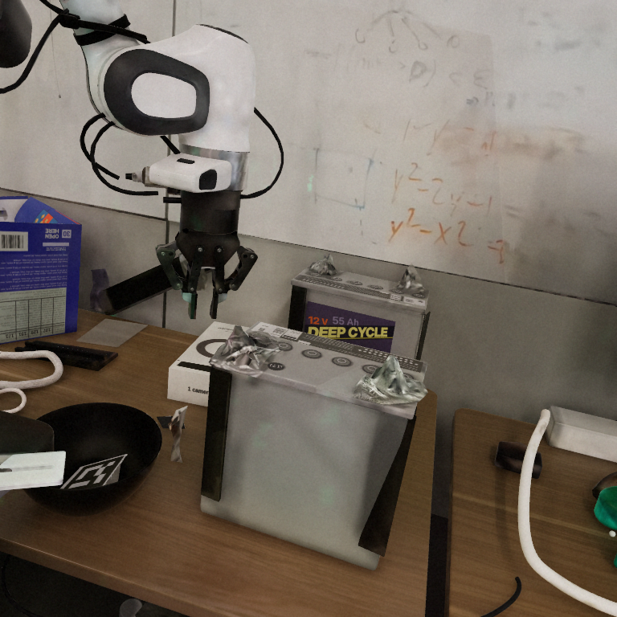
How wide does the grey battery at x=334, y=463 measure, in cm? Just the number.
22.2
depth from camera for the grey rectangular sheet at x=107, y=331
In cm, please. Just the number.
111.9
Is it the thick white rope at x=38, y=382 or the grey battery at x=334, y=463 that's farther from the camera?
thick white rope
